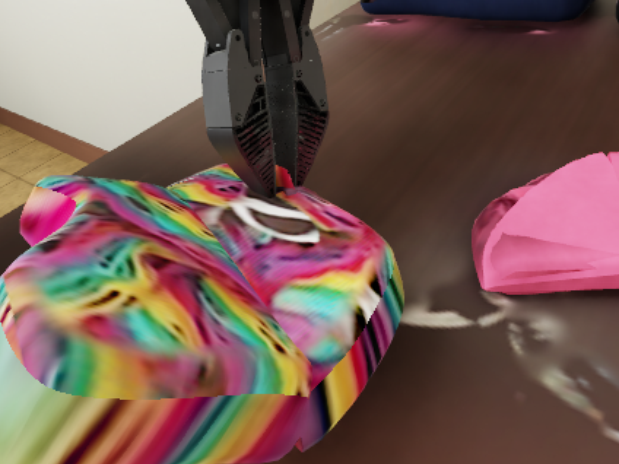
Q1. Give the depth of the rainbow striped garment at (111, 321) relative to the camera. Tell me briefly.
A1. Roughly 13 cm from the viewpoint.

Q2. Give the depth of the spot at pixel (405, 196) relative to the camera. Tell me briefly.
A2. About 39 cm from the camera.

Q3. The bright pink garment at (613, 222) from the spot at pixel (518, 155), distance? Tell me briefly.
A3. The distance is about 13 cm.

Q4. how far the rainbow striped garment at (111, 321) from the spot at pixel (405, 196)
Tell me briefly.
A4. Straight line: 29 cm.

